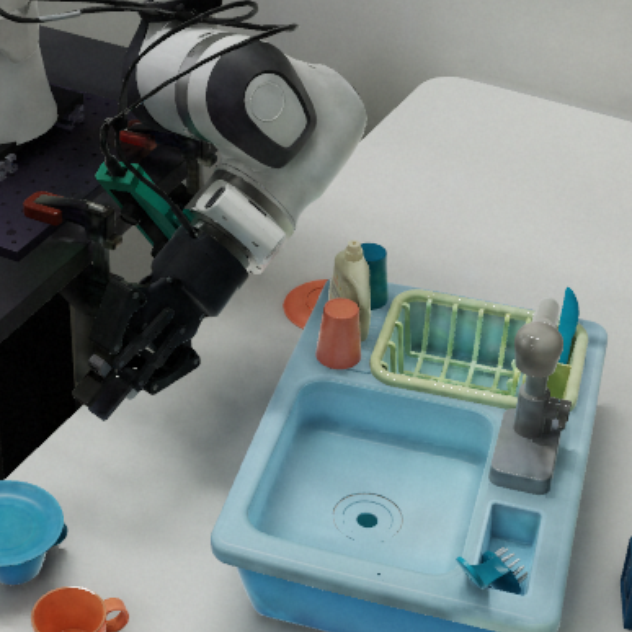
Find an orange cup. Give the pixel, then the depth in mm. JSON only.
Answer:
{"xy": [72, 631], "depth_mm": 1163}

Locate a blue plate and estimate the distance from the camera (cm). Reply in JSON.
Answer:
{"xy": [10, 529], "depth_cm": 119.3}

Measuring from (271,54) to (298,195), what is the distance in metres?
0.128

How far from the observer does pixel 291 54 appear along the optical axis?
6.890 feet

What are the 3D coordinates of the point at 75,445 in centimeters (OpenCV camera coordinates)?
(-22.4, 12.0, 134.7)

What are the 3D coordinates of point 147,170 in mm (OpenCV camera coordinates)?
(-179, -155, 1531)

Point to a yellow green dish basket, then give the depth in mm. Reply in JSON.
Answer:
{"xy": [378, 371], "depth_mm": 1283}

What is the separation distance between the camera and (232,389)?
1421 millimetres

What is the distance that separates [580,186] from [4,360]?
718 millimetres

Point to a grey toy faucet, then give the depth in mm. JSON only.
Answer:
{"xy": [539, 441], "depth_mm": 1206}

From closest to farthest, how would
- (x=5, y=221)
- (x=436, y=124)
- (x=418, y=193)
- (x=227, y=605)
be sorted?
(x=227, y=605) < (x=5, y=221) < (x=418, y=193) < (x=436, y=124)

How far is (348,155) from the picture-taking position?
126.5 centimetres

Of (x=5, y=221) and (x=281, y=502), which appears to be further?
(x=5, y=221)

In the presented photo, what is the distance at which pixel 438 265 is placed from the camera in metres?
1.609

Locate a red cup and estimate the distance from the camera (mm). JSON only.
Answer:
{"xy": [345, 322], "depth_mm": 1265}

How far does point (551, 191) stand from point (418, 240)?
0.662ft

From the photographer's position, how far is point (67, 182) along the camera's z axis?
4.869 ft

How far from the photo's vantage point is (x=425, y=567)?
3.894ft

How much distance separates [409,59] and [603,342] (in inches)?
30.51

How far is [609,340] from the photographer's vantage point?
1509 mm

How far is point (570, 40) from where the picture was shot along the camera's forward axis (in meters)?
1.876
